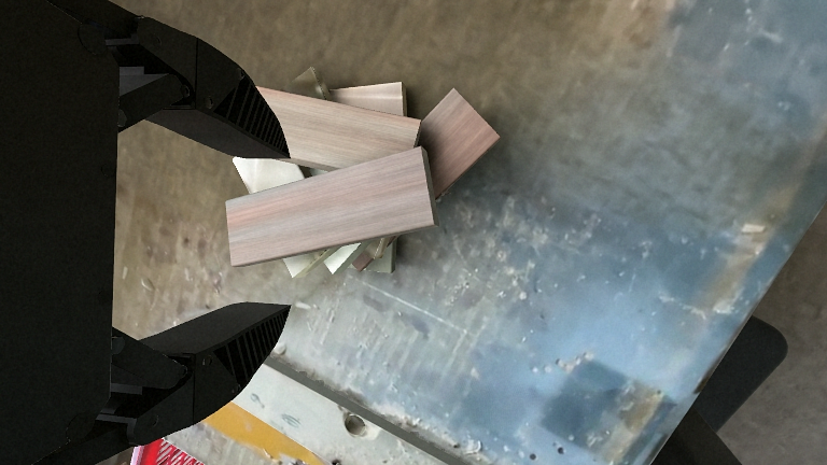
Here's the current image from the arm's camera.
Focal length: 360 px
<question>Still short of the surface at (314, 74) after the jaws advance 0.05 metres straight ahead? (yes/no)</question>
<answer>Yes.</answer>
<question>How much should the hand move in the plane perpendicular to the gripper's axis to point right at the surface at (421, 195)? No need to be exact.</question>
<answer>Right: 0.07 metres; up: 0.02 metres.</answer>
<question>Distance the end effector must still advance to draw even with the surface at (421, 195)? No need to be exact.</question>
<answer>0.04 metres.</answer>
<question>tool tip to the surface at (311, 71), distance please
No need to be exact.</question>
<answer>0.16 metres.</answer>
